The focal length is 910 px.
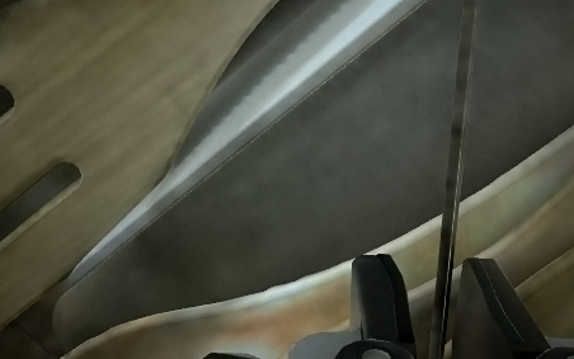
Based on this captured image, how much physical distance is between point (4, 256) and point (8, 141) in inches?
1.09

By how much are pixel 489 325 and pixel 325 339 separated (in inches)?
1.11

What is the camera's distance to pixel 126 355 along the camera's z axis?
214mm

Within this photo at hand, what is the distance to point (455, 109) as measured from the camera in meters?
0.160

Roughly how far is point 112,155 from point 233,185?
0.048 m

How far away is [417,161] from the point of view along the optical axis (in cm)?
22.5

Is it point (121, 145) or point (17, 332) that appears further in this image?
point (17, 332)

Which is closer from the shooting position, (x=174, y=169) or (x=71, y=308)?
(x=174, y=169)

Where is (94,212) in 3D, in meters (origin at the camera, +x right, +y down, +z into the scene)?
(-0.043, 0.007, 0.204)

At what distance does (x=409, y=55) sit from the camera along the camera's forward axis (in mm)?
211

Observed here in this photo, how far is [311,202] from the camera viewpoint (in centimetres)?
23.7

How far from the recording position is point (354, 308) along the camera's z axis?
0.533 ft

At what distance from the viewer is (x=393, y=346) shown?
0.128 meters

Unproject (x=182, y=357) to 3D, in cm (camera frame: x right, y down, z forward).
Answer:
(-2.4, 4.1, 21.3)

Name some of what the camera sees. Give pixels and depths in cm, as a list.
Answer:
- skewer (452,185): 16.4 cm
- wooden utensil (106,53): 19.1 cm

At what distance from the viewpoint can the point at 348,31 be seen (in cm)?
17.2

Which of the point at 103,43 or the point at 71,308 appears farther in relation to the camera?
the point at 71,308

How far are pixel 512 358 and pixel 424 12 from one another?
95mm
